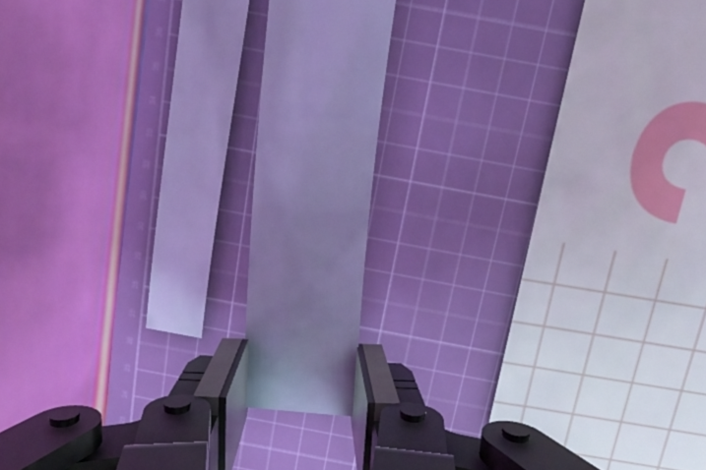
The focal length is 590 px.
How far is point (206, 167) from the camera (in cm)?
18.3
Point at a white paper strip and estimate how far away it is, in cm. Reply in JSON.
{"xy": [309, 47], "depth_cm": 13.9}
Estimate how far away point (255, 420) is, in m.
0.206
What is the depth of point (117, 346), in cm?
20.2
